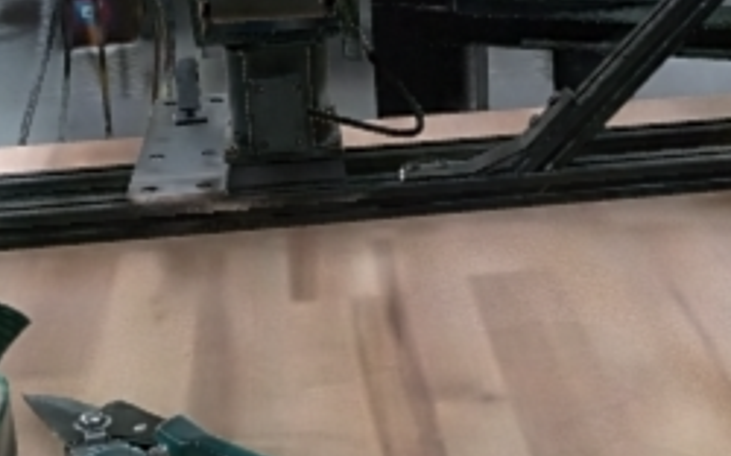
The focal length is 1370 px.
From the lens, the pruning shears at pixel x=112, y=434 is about 53.4 cm away.
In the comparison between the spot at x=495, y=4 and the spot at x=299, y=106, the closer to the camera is the spot at x=299, y=106.
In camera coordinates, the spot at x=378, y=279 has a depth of 67.9 cm.
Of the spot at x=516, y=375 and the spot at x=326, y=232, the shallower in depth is the spot at x=516, y=375.
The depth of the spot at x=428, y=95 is 109.6 cm.
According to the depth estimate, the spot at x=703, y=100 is 91.9 cm from the camera.
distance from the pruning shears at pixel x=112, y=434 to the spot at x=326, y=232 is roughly 23.2 cm
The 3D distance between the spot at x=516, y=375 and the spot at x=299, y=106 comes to 21.6 cm.
